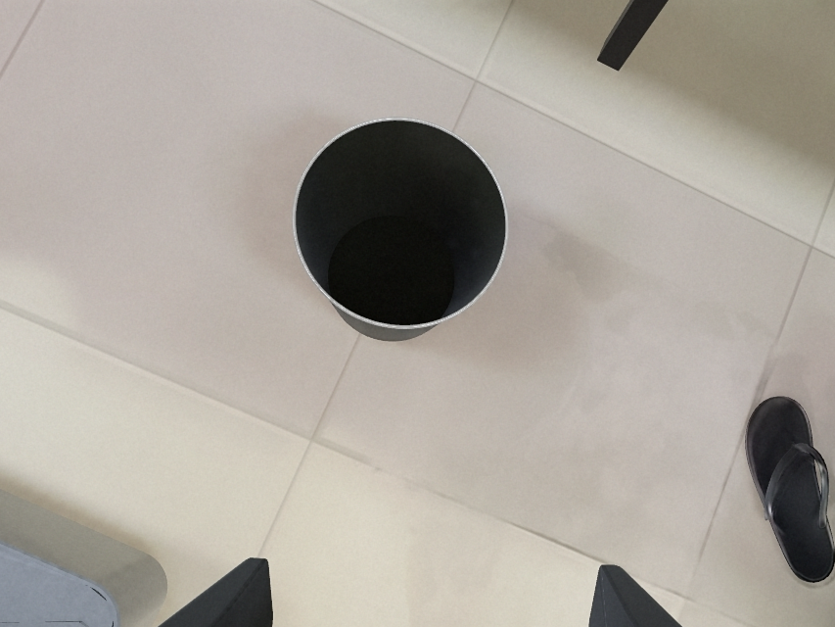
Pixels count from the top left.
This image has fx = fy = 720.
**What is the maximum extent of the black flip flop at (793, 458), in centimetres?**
I make the black flip flop at (793, 458) about 29.3 centimetres.

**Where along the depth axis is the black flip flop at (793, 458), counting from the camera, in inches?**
44.4 inches, roughly.

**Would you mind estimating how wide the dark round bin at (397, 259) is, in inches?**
10.6 inches

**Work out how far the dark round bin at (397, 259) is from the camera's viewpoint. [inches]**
Looks like 42.2 inches.

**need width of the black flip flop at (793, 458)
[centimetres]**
It's about 10.5 centimetres across.

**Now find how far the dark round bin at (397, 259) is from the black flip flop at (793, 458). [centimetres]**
They're about 69.0 centimetres apart.

